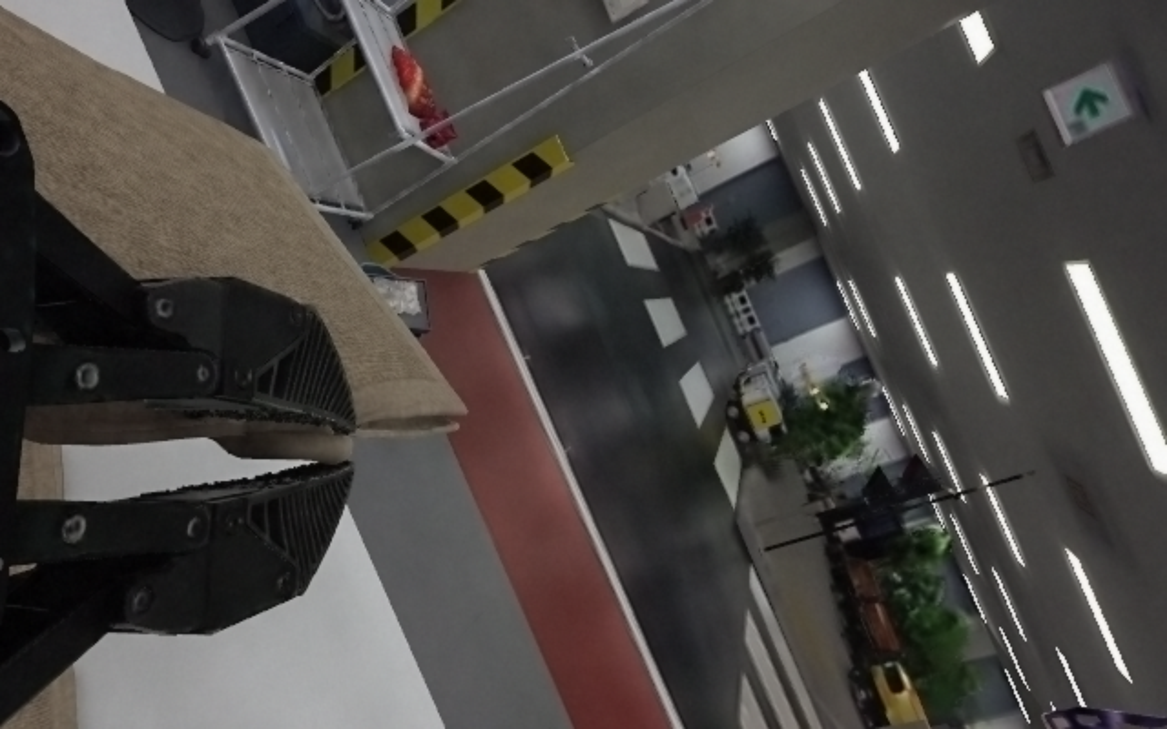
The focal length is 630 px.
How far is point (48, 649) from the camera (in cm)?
9.0
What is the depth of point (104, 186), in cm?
18.3
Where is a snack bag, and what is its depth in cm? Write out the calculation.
Location: (413, 86)
Opposite edges: (404, 51), (425, 116)
Span in pixels = √((425 - 404)² + (116 - 51)²) = 68 px
Actual span ≈ 20.8 cm
Distance from the camera = focal length × actual span / span in pixels = 630 × 20.8 / 68 = 192.7 cm
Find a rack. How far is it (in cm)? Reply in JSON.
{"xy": [367, 31], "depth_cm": 182.1}
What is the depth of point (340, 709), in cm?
48.2
